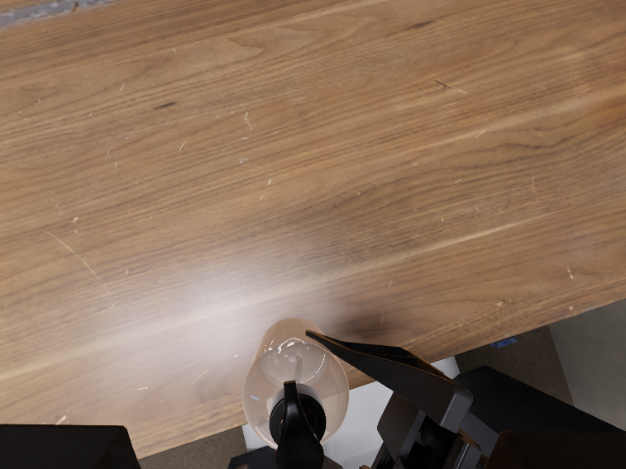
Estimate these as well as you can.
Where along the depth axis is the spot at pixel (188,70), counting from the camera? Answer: 0.388 meters.
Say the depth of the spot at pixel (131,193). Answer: 0.371 meters.
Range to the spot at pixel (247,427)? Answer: 0.848 meters.
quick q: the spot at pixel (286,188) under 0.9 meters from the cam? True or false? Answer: True.
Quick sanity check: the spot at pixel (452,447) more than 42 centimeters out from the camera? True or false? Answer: False.
